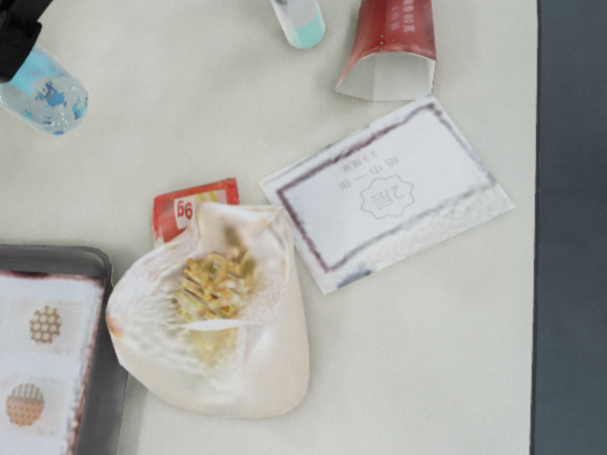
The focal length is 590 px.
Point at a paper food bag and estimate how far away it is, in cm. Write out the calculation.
Pixel: (266, 318)
Opposite edges: (192, 215), (217, 418)
Apparent size = √((217 - 192)² + (418 - 215)²) = 205 px
True size ≈ 17.1 cm
Depth = focal length · true size / apparent size = 590 · 17.1 / 205 = 49.2 cm
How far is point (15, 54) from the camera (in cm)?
43.8
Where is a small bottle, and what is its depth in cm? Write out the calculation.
Pixel: (305, 20)
Opposite edges: (280, 21), (318, 5)
Apparent size = √((318 - 280)² + (21 - 5)²) = 41 px
True size ≈ 3.8 cm
Depth = focal length · true size / apparent size = 590 · 3.8 / 41 = 54.7 cm
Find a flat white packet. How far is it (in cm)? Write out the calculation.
Pixel: (356, 203)
Opposite edges: (354, 131), (416, 252)
Apparent size = √((416 - 354)² + (252 - 131)²) = 136 px
True size ≈ 12.6 cm
Depth = focal length · true size / apparent size = 590 · 12.6 / 136 = 54.7 cm
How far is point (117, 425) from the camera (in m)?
0.500
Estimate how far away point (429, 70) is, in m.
0.530
